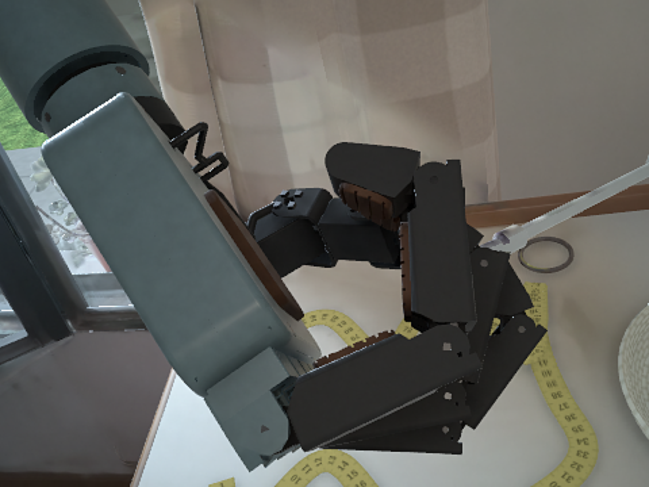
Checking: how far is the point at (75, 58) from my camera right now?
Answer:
about 9.4 inches
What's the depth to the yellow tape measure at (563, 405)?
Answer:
about 18.0 inches
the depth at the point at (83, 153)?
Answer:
about 7.6 inches
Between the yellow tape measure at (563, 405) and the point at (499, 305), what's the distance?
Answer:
about 9.4 inches
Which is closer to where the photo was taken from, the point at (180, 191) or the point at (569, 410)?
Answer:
the point at (180, 191)
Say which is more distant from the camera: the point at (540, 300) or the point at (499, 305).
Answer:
the point at (540, 300)
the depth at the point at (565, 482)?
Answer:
about 16.3 inches
